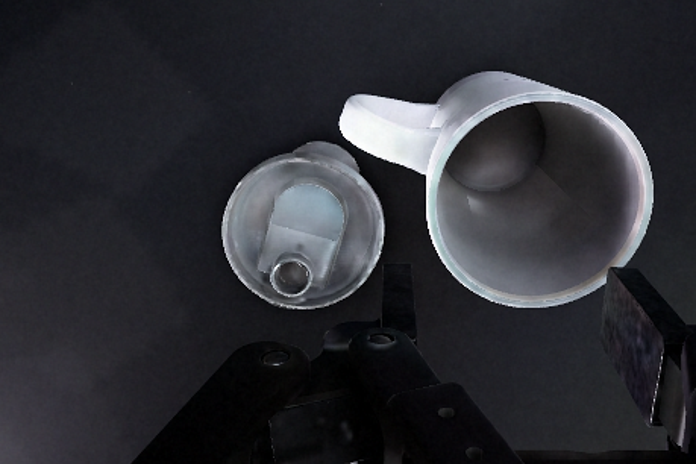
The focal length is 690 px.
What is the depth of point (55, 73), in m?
0.357
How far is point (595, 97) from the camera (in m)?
0.372
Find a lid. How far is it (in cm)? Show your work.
Pixel: (276, 244)
Endpoints: (230, 266), (375, 194)
Size in the image = sqrt((375 - 230)**2 + (266 - 194)**2) = 162 px
Physical size ~ 8.9 cm
Depth = focal length * physical size / size in the image = 690 * 8.9 / 162 = 37.9 cm
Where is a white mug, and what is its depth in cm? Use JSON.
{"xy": [501, 144], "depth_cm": 37.5}
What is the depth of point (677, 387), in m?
0.131
